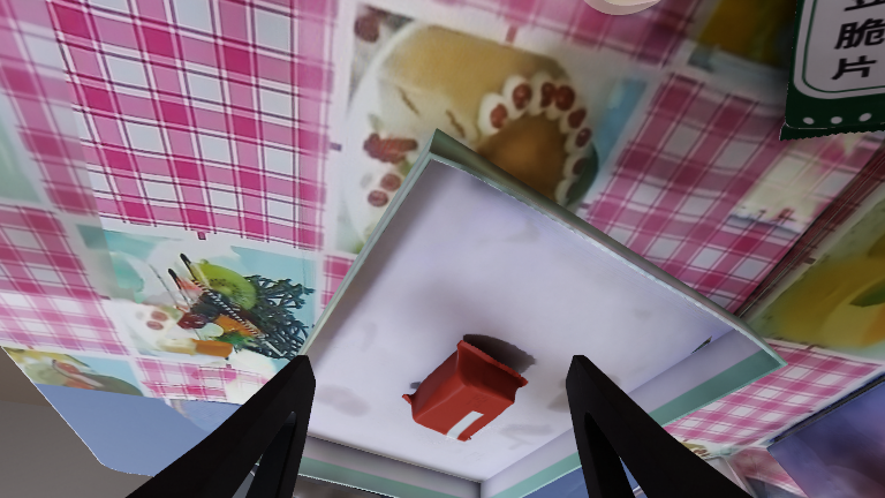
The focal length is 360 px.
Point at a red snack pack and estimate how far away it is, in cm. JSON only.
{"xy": [462, 391], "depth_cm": 22.0}
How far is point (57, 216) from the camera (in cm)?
17.7
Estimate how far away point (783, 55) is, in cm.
13.7
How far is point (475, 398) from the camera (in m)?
0.224
